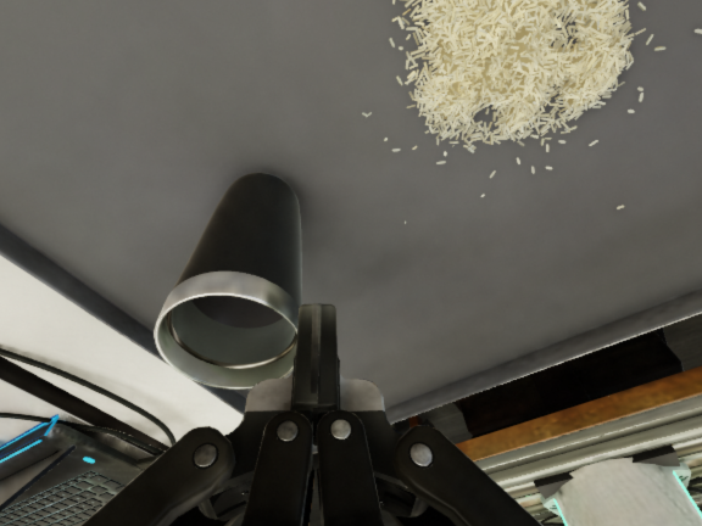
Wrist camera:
* **depth of the black tumbler at (238, 345):** 239 millimetres
* **the point at (570, 430)–the black laptop at (32, 520) distance:** 793 millimetres
* **viewer distance to the black laptop at (32, 520):** 583 millimetres
